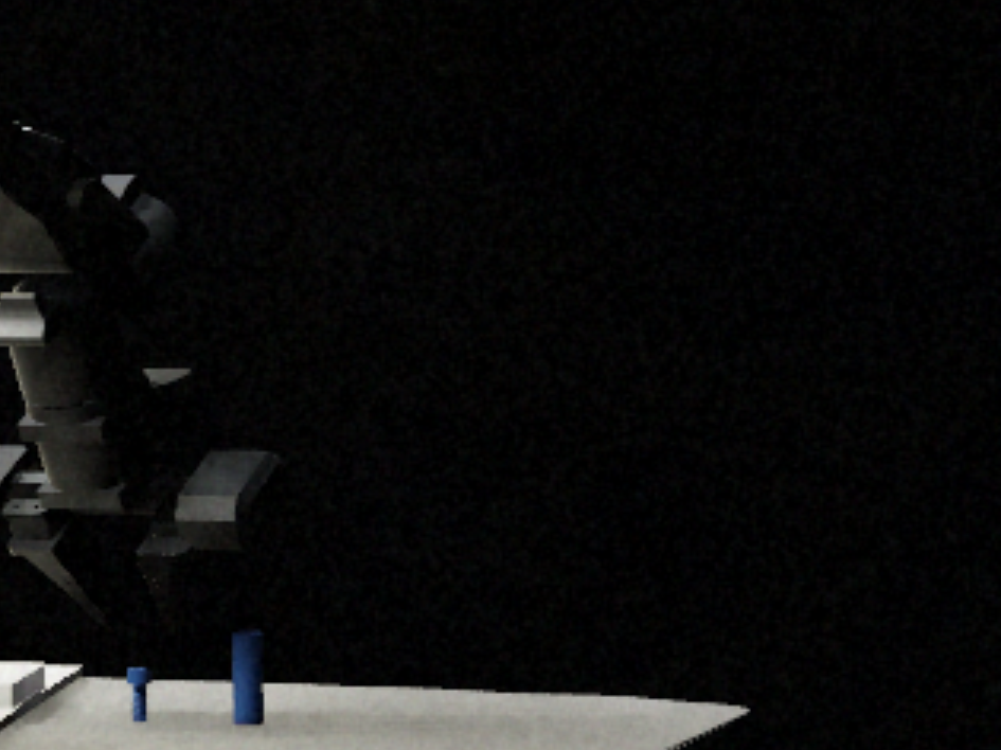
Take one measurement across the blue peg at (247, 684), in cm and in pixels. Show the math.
Actual span ~ 4.9 cm
Endpoints: (247, 632), (247, 724)
Span in the image = 724 - 632 = 92 px
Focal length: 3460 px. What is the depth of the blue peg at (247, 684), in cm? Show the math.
Depth = focal length * actual span / span in the image = 3460 * 4.9 / 92 = 184.3 cm
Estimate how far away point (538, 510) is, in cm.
232.2
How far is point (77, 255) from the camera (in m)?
1.721
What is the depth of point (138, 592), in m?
2.447
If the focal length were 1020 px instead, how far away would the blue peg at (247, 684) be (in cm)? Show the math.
Depth = focal length * actual span / span in the image = 1020 * 4.9 / 92 = 54.3 cm
